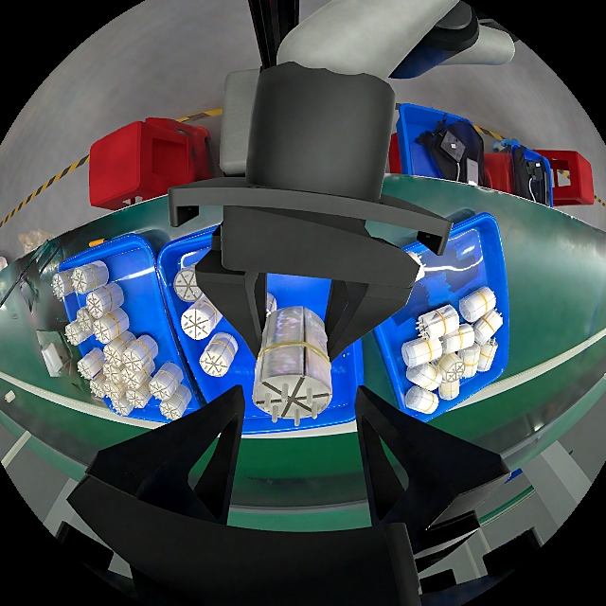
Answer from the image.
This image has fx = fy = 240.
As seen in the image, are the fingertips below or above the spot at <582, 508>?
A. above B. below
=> A
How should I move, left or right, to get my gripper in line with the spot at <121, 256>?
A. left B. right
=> A
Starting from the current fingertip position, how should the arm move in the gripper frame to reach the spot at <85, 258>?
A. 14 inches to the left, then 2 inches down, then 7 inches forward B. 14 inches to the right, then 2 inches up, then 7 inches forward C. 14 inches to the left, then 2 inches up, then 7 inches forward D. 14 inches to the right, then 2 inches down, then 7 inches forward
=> C
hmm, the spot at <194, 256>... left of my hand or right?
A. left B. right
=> A
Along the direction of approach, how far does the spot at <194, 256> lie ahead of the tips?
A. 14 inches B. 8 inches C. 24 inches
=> B
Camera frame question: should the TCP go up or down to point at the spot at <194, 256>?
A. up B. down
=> A
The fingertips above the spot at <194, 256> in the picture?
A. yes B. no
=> B
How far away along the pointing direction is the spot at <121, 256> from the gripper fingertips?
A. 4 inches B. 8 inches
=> B
